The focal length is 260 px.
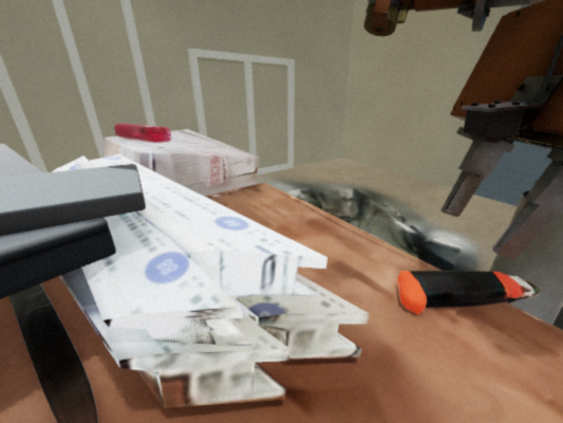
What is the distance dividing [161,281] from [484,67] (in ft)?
0.952

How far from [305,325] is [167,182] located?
8.48 inches

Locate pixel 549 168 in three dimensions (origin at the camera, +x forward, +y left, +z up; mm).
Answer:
(144, -162, 26)

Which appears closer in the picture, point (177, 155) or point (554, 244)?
point (177, 155)

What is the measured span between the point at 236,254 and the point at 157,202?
107 millimetres

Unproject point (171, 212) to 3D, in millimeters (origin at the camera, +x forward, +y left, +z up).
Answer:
(213, 85, 0)

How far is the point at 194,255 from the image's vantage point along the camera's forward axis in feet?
0.535

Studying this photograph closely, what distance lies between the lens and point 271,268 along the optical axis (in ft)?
0.545

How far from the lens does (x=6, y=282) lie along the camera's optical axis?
132mm

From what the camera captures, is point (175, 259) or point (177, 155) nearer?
point (175, 259)

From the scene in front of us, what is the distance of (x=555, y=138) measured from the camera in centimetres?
14.2

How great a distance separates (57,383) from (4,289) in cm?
7.7

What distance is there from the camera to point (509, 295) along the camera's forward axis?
0.688 feet

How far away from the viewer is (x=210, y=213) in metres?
0.219

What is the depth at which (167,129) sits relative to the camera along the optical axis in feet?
2.112

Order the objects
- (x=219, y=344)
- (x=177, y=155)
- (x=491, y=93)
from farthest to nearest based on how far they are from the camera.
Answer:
1. (x=177, y=155)
2. (x=491, y=93)
3. (x=219, y=344)

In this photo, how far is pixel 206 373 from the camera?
140mm
